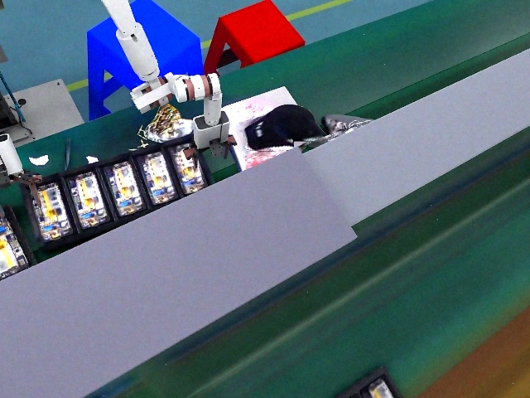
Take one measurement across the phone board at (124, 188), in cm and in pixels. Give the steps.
Physical size ≈ 7.5 cm
Edges: (111, 193), (138, 184)
Apparent size = √((138 - 111)² + (193 - 184)²) = 28 px
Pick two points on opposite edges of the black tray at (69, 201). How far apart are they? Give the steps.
Physical size ≈ 19.4 cm
Edges: (106, 158), (124, 222)
Apparent size = √((124 - 106)² + (222 - 158)²) = 66 px
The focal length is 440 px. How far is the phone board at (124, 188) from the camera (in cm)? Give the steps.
Distance from the camera = focal length · physical size / apparent size = 440 · 7.5 / 28 = 117.9 cm
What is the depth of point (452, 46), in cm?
176.8
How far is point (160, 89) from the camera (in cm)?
119.2
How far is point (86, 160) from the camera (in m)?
1.270
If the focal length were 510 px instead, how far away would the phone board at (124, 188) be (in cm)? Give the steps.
Distance from the camera = focal length · physical size / apparent size = 510 · 7.5 / 28 = 136.6 cm
